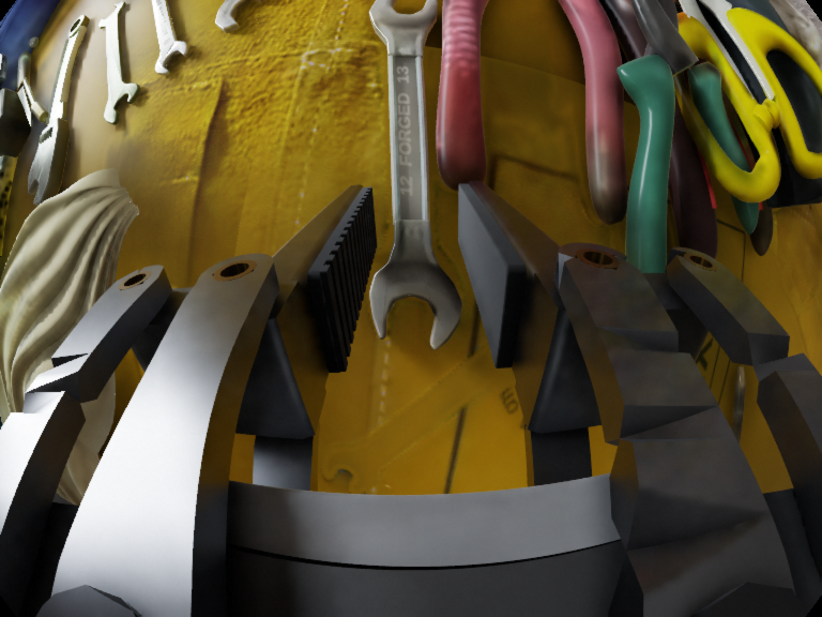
### Need the left-right offset of the pink handled pliers at (610, 91) wrt the fingertips. Answer in centimetres.
7.2 cm right

### teleop check: sideways distance from claw to the silver adjustable wrench at (47, 168) in centimetres?
20.7 cm left

### How far should the end effector advance along its axis to be level with the silver adjustable wrench at (47, 168) in centimetres?
2.1 cm

### What is the forward (approach-axis) distance from the jaw tips to the large silver open-end wrench at (410, 185) in centimetres?
0.8 cm

### Quick check: fingertips to the small open end wrench at (115, 99), along the approach axis, how far in centimetres?
4.1 cm

### quick check: the small open end wrench at (115, 99) left or right of the tool tip
left

### Which one is closer to the fingertips here, point (477, 36) or point (200, 89)?
point (477, 36)

### Euclidean distance, fingertips → point (476, 62) in centimetres?
6.0 cm

